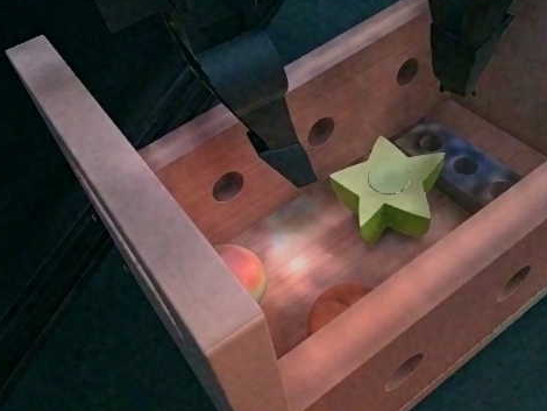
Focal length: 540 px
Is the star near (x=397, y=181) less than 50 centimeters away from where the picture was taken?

yes

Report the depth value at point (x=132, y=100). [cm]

31.2

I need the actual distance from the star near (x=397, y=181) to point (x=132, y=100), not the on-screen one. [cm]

16.6

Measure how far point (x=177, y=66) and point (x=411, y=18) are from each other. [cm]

16.5

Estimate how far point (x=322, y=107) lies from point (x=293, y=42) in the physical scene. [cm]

15.3

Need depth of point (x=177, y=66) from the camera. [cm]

35.0

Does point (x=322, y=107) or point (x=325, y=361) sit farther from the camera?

point (x=322, y=107)

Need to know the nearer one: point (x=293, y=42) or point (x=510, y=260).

point (x=510, y=260)

